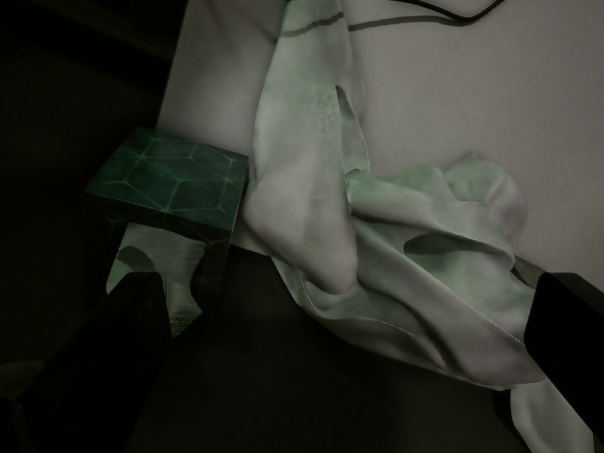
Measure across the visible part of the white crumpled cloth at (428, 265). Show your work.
Actual span ≈ 31.4 cm
Opposite edges: (261, 93), (540, 380)
Span in pixels = sqrt((540 - 261)^2 + (380 - 93)^2) = 400 px
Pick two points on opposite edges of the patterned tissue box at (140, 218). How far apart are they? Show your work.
Actual span ≈ 10.7 cm
Opposite edges: (82, 205), (230, 239)
Span in pixels = sqrt((230 - 82)^2 + (239 - 205)^2) = 152 px
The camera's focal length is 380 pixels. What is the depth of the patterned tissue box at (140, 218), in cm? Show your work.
Depth = focal length * actual span / span in pixels = 380 * 10.7 / 152 = 26.7 cm
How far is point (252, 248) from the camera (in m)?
0.462
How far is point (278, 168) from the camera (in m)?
0.346
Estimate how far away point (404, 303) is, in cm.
30.7
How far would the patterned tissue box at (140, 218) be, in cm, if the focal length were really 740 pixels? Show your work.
Depth = focal length * actual span / span in pixels = 740 * 10.7 / 152 = 52.1 cm
